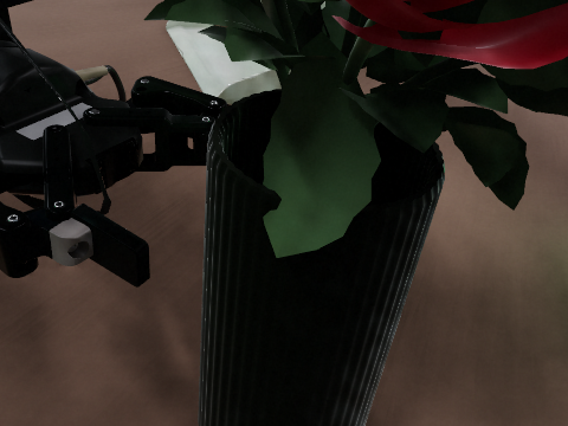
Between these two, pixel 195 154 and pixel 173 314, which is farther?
pixel 173 314

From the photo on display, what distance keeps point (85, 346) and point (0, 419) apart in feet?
0.211

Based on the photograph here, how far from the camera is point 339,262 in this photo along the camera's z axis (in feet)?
0.714

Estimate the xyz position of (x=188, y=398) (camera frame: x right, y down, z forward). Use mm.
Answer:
(-58, 112, 370)

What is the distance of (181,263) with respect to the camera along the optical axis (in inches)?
18.26

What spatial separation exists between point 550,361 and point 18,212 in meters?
0.358

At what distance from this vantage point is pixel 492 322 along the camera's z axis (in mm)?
448

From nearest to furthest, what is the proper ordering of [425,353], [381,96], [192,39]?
[381,96]
[425,353]
[192,39]

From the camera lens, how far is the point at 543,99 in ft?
0.662

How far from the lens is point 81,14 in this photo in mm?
828

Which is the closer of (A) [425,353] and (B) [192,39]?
(A) [425,353]

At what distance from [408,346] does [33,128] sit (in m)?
0.276

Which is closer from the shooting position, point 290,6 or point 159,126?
point 290,6

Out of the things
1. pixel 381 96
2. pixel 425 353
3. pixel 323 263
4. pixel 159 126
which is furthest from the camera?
pixel 425 353

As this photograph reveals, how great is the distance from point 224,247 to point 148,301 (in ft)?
0.690

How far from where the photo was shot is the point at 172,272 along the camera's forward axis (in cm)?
45.5

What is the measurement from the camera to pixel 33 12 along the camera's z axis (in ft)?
2.678

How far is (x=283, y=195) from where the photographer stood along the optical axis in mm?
207

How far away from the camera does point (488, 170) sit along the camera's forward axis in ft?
0.727

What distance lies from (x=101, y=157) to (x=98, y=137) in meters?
0.017

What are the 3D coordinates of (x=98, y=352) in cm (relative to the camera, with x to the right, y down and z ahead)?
(-11.8, 8.8, 39.1)

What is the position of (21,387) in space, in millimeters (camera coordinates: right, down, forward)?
(-155, 103, 365)

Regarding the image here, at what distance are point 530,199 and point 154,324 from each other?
0.382m
